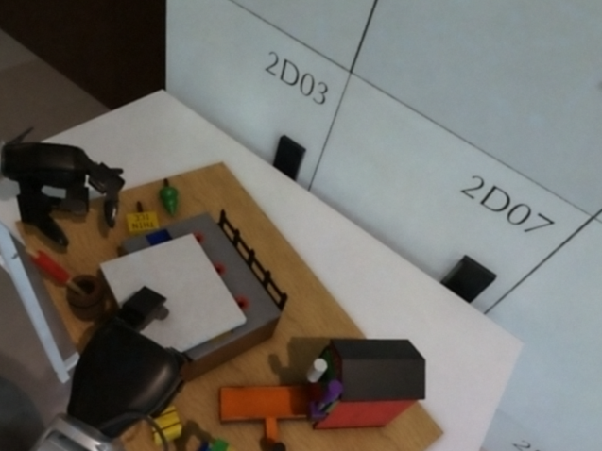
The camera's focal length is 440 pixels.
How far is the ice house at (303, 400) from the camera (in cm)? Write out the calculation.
Actual span ≈ 23.0 cm
Edge pixels: (233, 424), (425, 359)
Apparent span = sqrt((425 - 233)^2 + (424 - 359)^2) = 203 px
Distance from the camera = focal length * actual span / apparent span = 440 * 23.0 / 203 = 49.9 cm
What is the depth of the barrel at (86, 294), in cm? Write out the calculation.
Actual span ≈ 6.0 cm
Edge pixels: (86, 274), (86, 321)
Apparent span = 321 - 274 = 47 px
Distance from the camera = focal length * actual span / apparent span = 440 * 6.0 / 47 = 56.2 cm
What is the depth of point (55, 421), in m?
0.36
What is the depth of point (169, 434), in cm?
46.9
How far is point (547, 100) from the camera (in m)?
0.52
